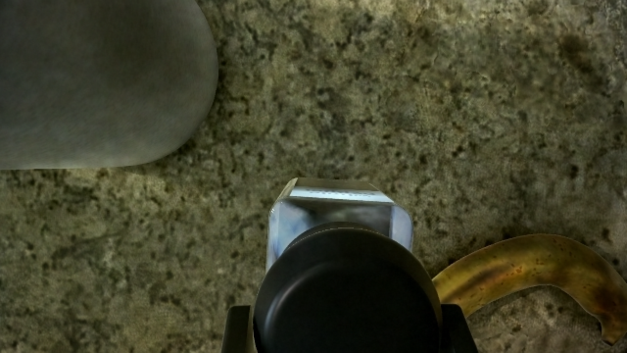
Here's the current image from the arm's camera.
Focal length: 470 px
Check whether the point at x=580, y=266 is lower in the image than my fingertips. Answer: No
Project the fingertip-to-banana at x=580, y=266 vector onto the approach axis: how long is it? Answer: ~14.3 centimeters
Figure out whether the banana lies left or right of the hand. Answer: Right
